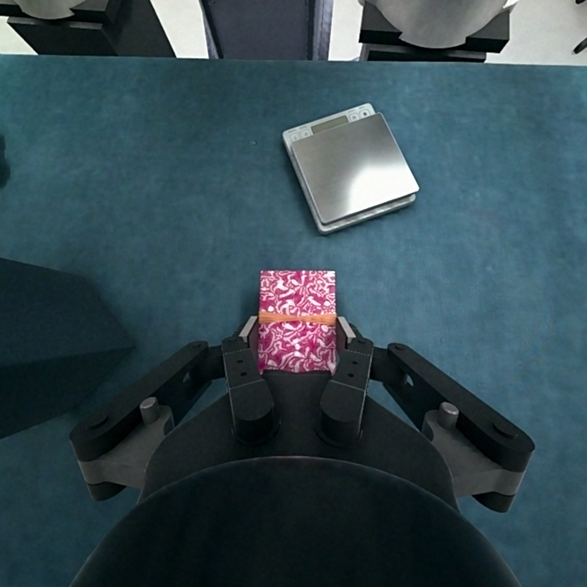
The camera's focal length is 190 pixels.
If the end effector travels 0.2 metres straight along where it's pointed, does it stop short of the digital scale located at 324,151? No
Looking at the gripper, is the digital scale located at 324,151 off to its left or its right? Right
